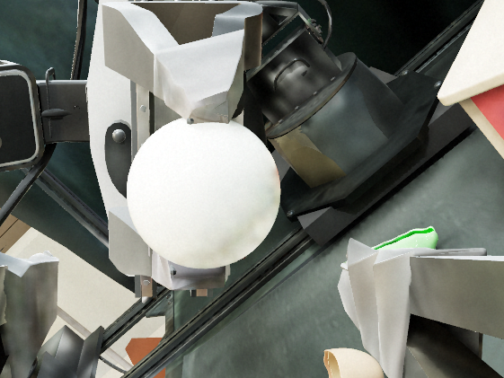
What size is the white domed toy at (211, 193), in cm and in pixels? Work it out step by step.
Real size ≈ 3.7 cm
Opposite edges: (126, 189), (280, 197)
Size in the image = √((280 − 126)² + (197 − 189)²) = 154 px
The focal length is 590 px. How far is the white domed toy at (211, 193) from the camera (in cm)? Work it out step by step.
Depth = focal length × real size / size in the image = 590 × 3.7 / 154 = 14.2 cm
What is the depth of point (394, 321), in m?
0.10
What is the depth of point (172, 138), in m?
0.14
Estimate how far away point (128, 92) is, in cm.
24.7
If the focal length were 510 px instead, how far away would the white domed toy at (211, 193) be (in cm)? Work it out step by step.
Depth = focal length × real size / size in the image = 510 × 3.7 / 154 = 12.3 cm
